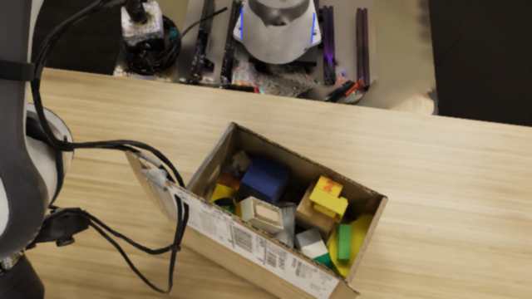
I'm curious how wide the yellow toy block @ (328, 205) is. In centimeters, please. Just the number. 4.8
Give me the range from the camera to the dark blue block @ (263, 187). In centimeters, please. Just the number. 63.0
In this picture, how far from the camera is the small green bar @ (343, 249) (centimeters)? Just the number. 59.2
